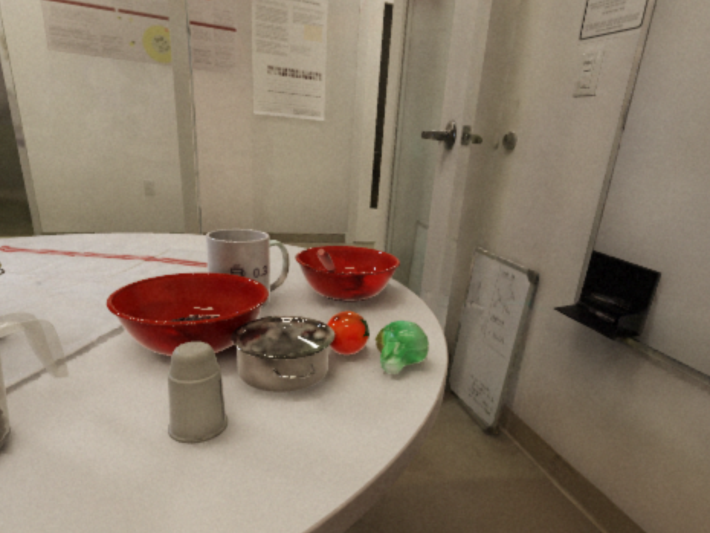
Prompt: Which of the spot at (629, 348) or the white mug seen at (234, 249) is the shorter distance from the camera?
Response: the white mug seen at (234, 249)

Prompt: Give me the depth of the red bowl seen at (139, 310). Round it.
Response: 0.51 m

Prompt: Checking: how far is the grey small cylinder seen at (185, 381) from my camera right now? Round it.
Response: 0.33 m

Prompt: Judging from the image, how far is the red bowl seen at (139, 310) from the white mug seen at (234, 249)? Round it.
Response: 0.13 m

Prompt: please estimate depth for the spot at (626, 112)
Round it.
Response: 1.04 m

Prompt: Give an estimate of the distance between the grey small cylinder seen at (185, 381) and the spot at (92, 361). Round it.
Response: 0.19 m

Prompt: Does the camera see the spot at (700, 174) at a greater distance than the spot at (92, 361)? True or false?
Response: true

